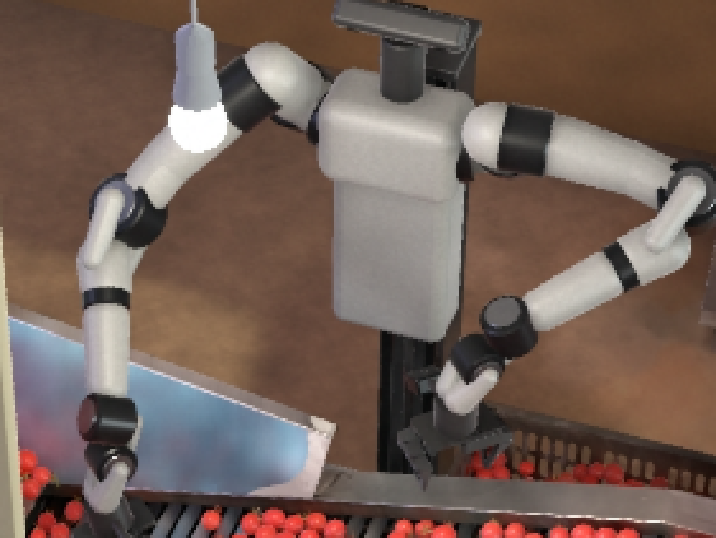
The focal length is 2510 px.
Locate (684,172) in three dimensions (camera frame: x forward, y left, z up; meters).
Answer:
(3.159, -0.411, 0.122)

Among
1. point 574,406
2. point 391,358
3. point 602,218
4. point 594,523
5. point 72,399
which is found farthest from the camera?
point 602,218

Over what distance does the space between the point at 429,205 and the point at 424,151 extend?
0.120 metres

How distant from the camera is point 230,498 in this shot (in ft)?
11.308

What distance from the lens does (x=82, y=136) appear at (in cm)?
517.6

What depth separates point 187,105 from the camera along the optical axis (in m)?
2.574

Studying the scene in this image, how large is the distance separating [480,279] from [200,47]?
238.6cm

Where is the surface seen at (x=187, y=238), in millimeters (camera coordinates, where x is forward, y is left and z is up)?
(4947, 335, 60)

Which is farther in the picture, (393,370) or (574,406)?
(574,406)

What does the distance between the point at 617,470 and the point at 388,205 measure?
24.00 inches

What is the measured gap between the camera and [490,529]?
326.9 centimetres

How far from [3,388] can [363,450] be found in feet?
7.376

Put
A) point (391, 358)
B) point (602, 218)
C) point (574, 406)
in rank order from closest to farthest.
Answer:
point (391, 358) < point (574, 406) < point (602, 218)

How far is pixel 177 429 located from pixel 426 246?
1.393 feet

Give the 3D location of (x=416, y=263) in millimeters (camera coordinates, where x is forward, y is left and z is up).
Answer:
(3470, -81, 7)

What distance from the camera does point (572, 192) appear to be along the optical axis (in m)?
5.065

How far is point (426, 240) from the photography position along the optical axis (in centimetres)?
343.5

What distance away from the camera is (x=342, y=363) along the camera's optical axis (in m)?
4.693

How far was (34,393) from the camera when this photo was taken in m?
3.524

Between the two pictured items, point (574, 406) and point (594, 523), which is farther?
point (574, 406)

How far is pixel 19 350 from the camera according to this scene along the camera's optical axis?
351.1cm

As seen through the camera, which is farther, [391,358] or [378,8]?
[391,358]

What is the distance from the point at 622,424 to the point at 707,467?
2.885 feet
